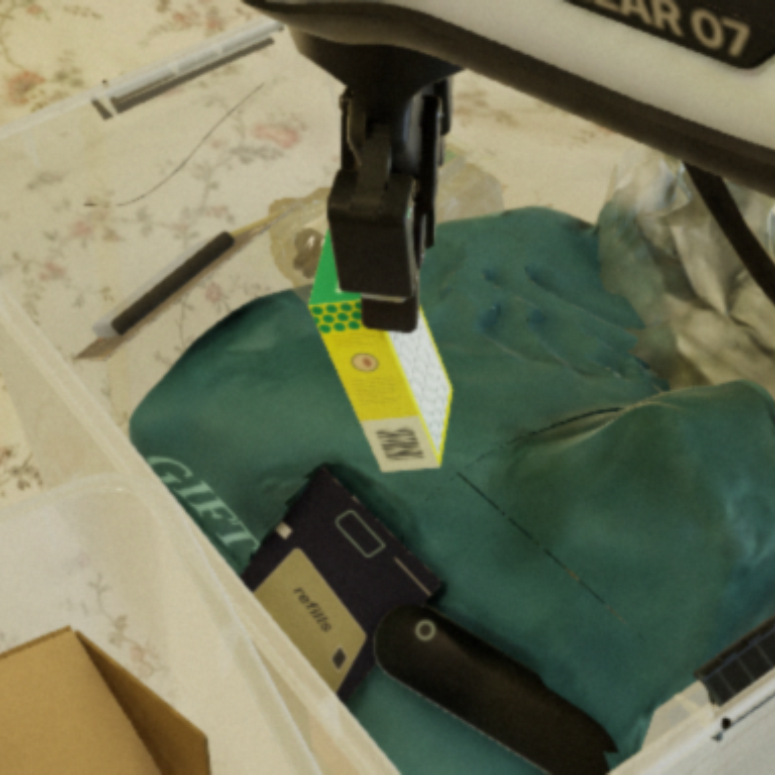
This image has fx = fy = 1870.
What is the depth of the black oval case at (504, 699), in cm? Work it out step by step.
Actual span ≈ 13.0 cm
Opposite edges: (379, 622), (607, 762)
Span in pixels = √((607 − 379)² + (762 − 622)²) = 268 px
Distance = focal length × actual span / span in pixels = 1870 × 13.0 / 268 = 90.7 cm
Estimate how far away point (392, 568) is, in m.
0.926
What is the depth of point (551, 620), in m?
0.886
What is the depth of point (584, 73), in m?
0.389
